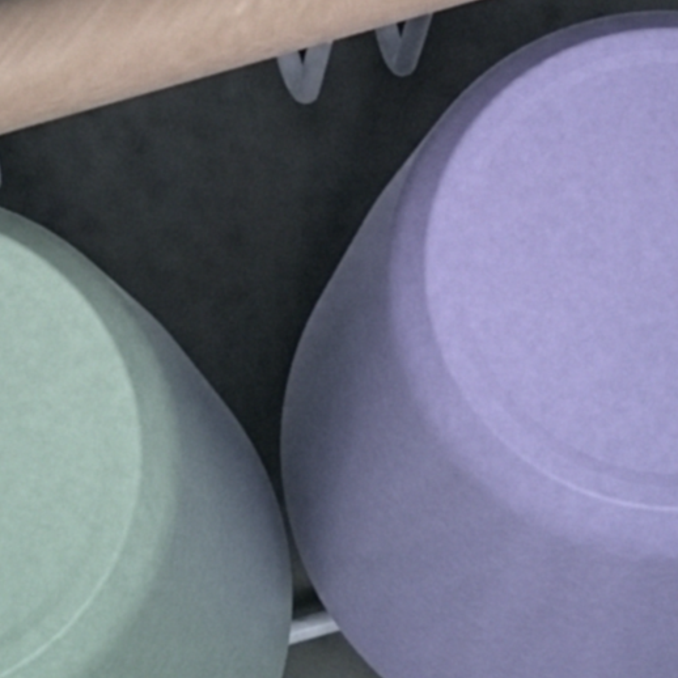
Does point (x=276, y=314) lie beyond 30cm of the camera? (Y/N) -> Y
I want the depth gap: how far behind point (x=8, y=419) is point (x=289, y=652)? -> 14.3cm
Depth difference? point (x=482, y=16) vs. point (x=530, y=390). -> 15.4cm
